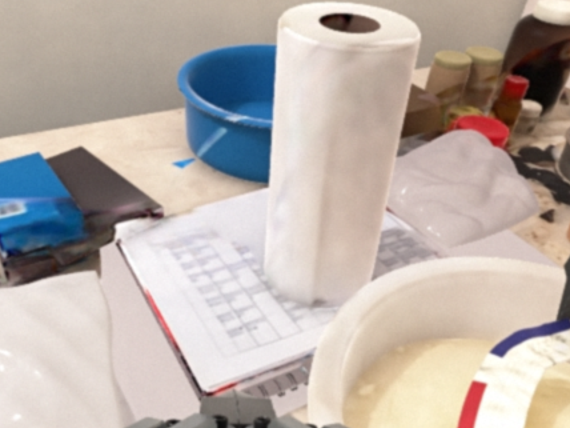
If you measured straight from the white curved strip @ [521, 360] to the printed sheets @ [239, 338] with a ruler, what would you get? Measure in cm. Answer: They're about 22 cm apart.
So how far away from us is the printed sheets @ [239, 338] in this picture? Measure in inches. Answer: Roughly 18 in from the viewpoint.
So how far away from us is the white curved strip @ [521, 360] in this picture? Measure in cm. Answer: Somewhere near 31 cm.
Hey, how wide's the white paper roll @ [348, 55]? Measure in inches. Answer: 4 in
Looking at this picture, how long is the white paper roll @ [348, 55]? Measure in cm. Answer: Somewhere around 24 cm.
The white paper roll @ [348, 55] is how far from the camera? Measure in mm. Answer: It's roughly 363 mm from the lens.
